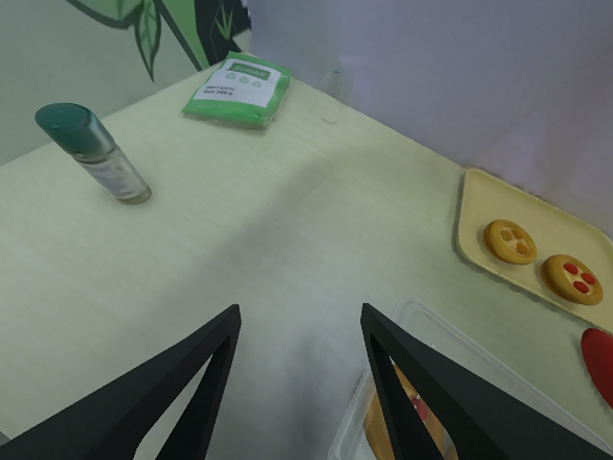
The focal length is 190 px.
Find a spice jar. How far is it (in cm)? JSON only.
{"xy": [105, 170], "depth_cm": 17.9}
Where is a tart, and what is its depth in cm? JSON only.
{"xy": [569, 280], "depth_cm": 26.1}
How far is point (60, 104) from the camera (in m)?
0.151
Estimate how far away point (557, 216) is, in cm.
35.6
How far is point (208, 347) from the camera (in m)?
0.069
